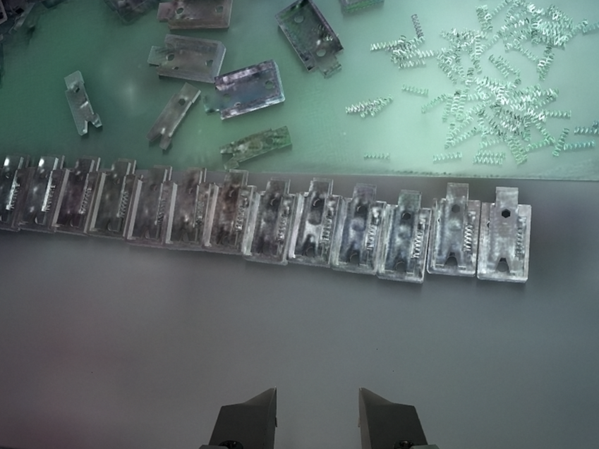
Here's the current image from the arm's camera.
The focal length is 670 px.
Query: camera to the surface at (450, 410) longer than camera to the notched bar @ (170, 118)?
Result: Nope.
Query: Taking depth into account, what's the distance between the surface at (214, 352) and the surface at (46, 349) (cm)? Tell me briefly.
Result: roughly 8 cm
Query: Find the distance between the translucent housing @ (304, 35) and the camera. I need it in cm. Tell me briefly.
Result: Around 31 cm.
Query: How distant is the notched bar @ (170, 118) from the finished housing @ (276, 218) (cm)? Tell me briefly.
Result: Approximately 7 cm.
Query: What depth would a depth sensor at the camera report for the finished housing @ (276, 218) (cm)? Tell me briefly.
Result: The camera is 28 cm from the finished housing @ (276, 218).
